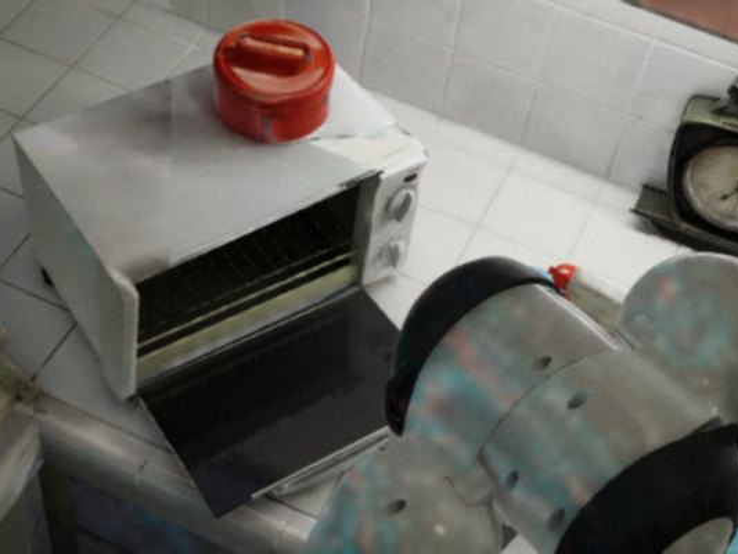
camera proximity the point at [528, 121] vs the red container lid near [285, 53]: red container lid near [285, 53]
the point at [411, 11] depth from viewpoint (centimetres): 154
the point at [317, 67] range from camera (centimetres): 128
